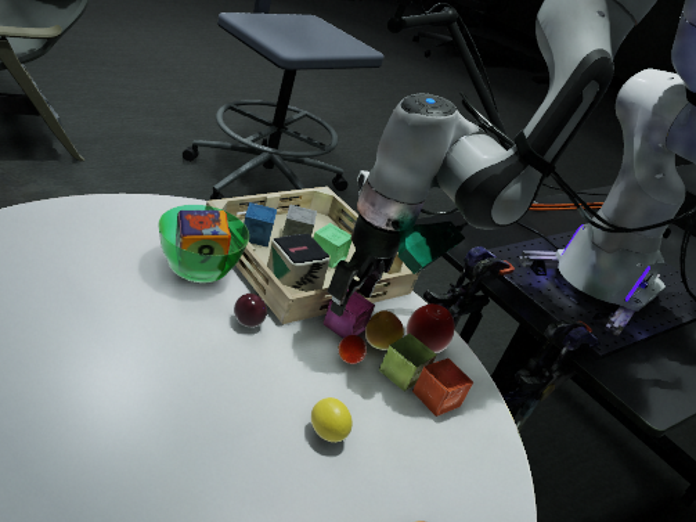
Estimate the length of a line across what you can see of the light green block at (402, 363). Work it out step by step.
Actual span ≈ 7.4 cm
Edge pixels: (390, 379), (421, 342)
Span in pixels = √((421 − 390)² + (379 − 342)²) = 48 px
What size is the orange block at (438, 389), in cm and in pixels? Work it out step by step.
Actual span ≈ 7.5 cm
Edge pixels: (424, 404), (460, 368)
Span in pixels = √((460 − 424)² + (404 − 368)²) = 51 px
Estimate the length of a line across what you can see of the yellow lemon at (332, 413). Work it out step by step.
Actual span ≈ 5.6 cm
Edge pixels: (332, 397), (332, 441)
Span in pixels = 441 − 397 = 44 px
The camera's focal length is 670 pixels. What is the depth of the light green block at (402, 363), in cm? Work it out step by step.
Distance from the camera = focal length × actual span ÷ span in pixels = 670 × 7.4 ÷ 48 = 103.3 cm
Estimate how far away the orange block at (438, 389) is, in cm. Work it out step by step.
Distance from the camera = focal length × actual span ÷ span in pixels = 670 × 7.5 ÷ 51 = 98.5 cm
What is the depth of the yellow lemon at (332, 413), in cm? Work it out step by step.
Distance from the camera = focal length × actual span ÷ span in pixels = 670 × 5.6 ÷ 44 = 85.3 cm
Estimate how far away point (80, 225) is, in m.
1.190
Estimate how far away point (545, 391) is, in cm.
115.0
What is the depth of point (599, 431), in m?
2.112
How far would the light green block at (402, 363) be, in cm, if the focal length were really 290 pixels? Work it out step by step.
Distance from the camera = focal length × actual span ÷ span in pixels = 290 × 7.4 ÷ 48 = 44.7 cm
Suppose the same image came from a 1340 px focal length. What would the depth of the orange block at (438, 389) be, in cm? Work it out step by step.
Distance from the camera = focal length × actual span ÷ span in pixels = 1340 × 7.5 ÷ 51 = 197.1 cm
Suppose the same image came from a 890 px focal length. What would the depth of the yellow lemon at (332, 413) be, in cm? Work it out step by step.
Distance from the camera = focal length × actual span ÷ span in pixels = 890 × 5.6 ÷ 44 = 113.3 cm
